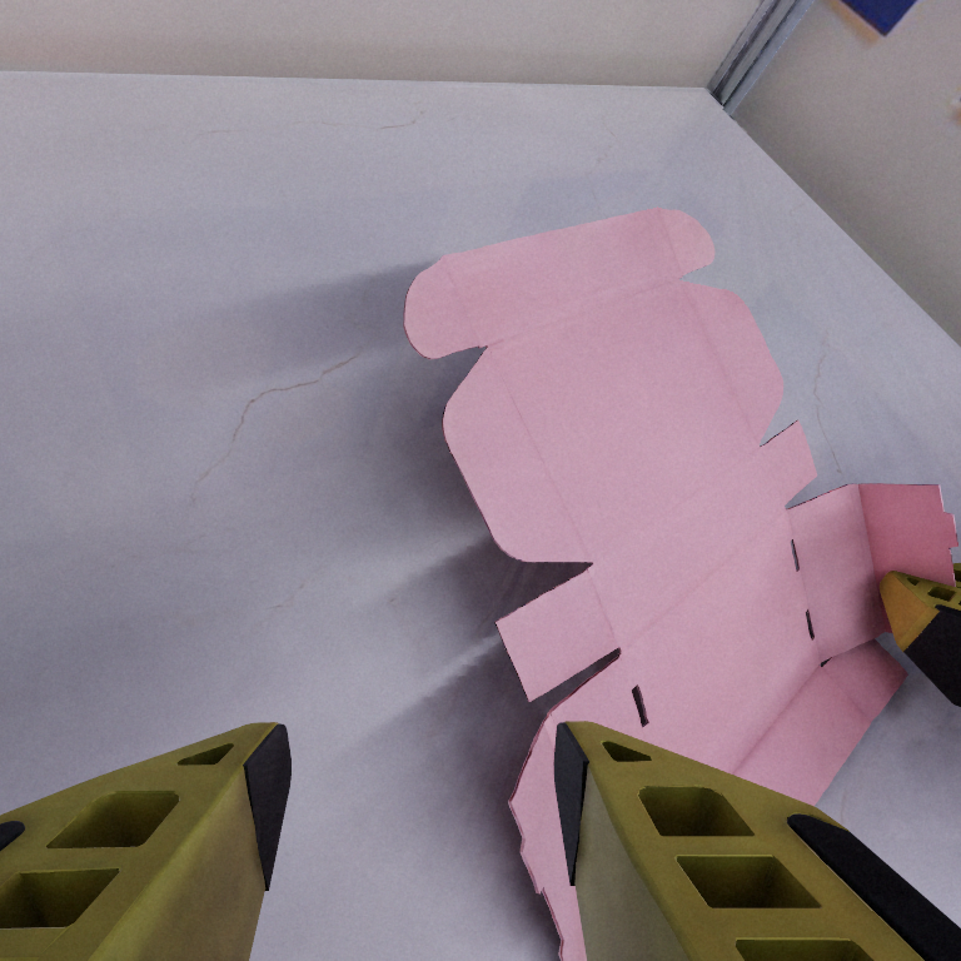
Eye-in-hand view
- What's the horizontal offset of the pink box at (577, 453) from the tool tip in this view?
- Right 60 mm
- remaining fingertip advance to the pink box?
- 153 mm
- does pixel (517, 463) fall within 80 mm of gripper tips
- Nope
